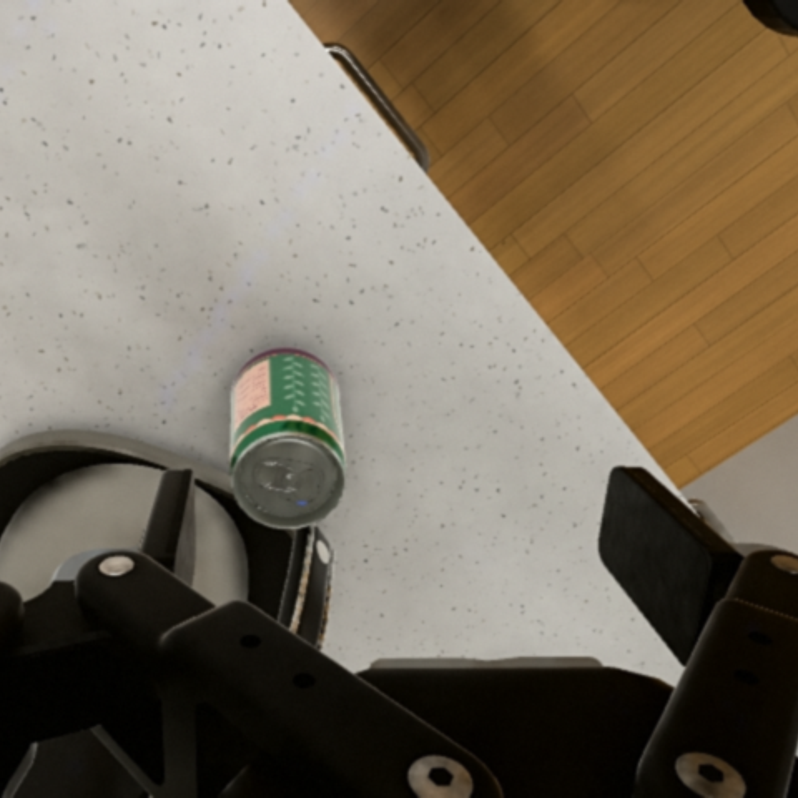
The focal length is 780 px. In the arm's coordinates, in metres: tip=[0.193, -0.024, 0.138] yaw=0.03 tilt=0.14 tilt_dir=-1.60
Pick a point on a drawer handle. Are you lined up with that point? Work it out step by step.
Drawer handle: pixel (378, 95)
Spot straight below the gripper: (325, 215)
Error right in the picture ≈ 0.034 m
Error up in the picture ≈ 0.046 m
Picture right, in the arm's axes = (cos(yaw), sin(yaw)) = (cos(0.03), sin(0.03)) = (1.000, 0.030)
Picture up, in the arm's axes = (-sin(yaw), cos(yaw)) = (-0.030, 1.000)
Move = error right × picture right + error up × picture up = 0.034 × (1.000, 0.030) + 0.046 × (-0.030, 1.000) = (0.033, 0.047) m
New position = tip + move = (0.193, -0.024) + (0.033, 0.047) = (0.226, 0.023) m
Length of the move = √(0.033² + 0.047²) = 0.057 m
Lined up (within 0.02 m)? 0.057 ≥ 0.02, so no
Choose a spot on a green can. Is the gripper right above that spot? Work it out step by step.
Green can: pixel (300, 389)
Spot straight below the gripper: (325, 215)
Error right in the picture ≈ -0.012 m
Error up in the picture ≈ -0.070 m
Picture right, in the arm's axes = (cos(yaw), sin(yaw)) = (cos(0.03), sin(0.03)) = (1.000, 0.030)
Picture up, in the arm's axes = (-sin(yaw), cos(yaw)) = (-0.030, 1.000)
Move = error right × picture right + error up × picture up = -0.012 × (1.000, 0.030) + (-0.070) × (-0.030, 1.000) = (-0.010, -0.070) m
New position = tip + move = (0.193, -0.024) + (-0.010, -0.070) = (0.183, -0.094) m
Length of the move = √((-0.010)² + (-0.070)²) = 0.071 m
Lined up (within 0.02 m)? 0.071 ≥ 0.02, so no
